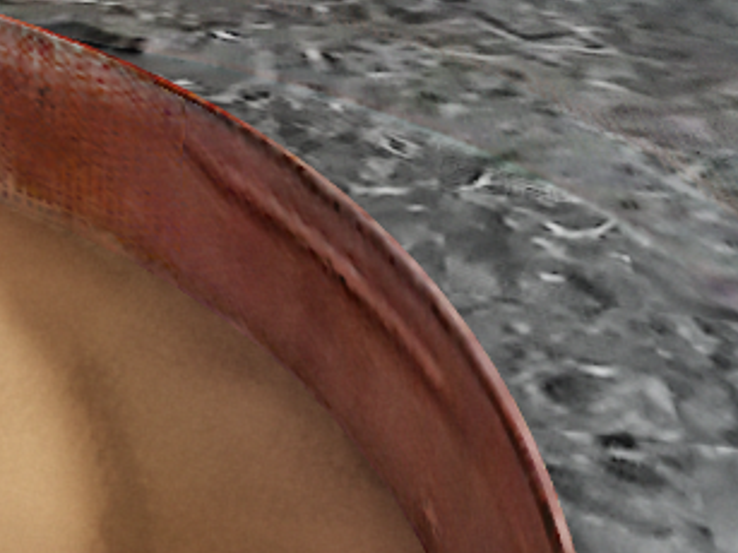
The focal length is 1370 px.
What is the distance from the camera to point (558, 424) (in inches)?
6.47

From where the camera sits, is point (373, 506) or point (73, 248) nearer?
point (373, 506)

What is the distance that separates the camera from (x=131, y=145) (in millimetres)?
166

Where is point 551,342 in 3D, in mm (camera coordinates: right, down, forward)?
(23, 8, 178)

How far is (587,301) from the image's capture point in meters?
0.186

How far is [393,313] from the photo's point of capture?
138mm

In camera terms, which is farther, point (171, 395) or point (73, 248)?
point (73, 248)

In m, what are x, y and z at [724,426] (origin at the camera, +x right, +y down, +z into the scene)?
(0.043, 0.018, 0.168)

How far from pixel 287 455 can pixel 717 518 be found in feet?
0.159

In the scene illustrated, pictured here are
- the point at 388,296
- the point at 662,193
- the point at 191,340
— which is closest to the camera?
the point at 388,296

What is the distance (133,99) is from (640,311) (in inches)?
2.88

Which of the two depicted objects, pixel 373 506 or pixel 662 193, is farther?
pixel 662 193

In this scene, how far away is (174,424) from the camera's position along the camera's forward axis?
0.497ft

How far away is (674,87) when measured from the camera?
24.6cm

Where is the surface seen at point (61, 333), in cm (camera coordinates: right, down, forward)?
(-3.7, 0.7, 16.2)

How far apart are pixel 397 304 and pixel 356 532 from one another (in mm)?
24

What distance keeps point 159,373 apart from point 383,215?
0.171 ft

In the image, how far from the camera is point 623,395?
17.1cm

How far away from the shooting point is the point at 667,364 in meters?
0.177

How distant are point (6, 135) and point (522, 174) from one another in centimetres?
8.0

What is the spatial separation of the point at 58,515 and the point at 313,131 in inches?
3.72

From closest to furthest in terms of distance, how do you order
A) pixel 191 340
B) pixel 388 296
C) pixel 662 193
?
pixel 388 296 < pixel 191 340 < pixel 662 193

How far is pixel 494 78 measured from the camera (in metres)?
0.240
